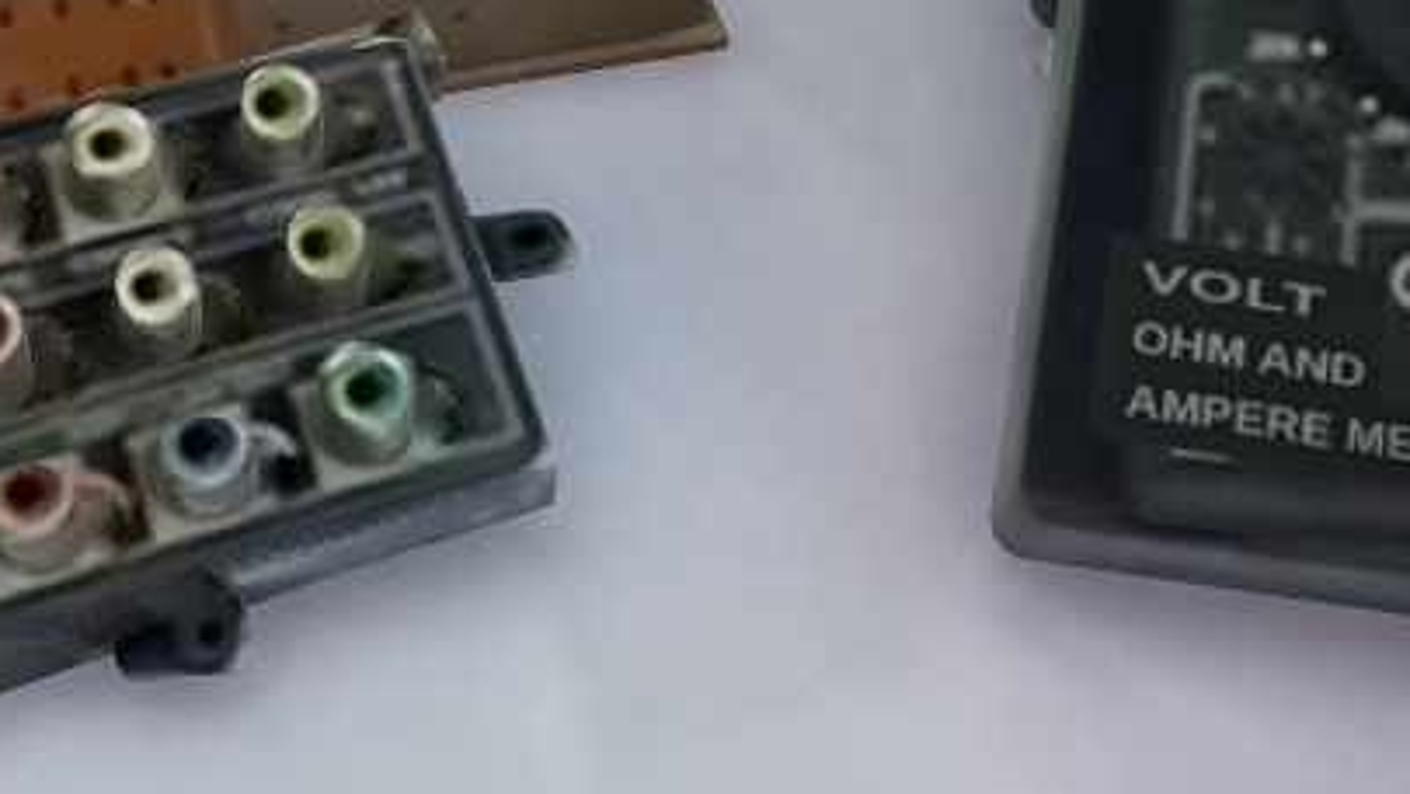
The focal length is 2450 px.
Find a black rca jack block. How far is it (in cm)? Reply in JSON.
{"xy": [29, 398], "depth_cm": 22.6}
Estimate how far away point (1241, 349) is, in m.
0.220
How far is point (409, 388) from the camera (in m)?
0.220
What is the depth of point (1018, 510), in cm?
22.5
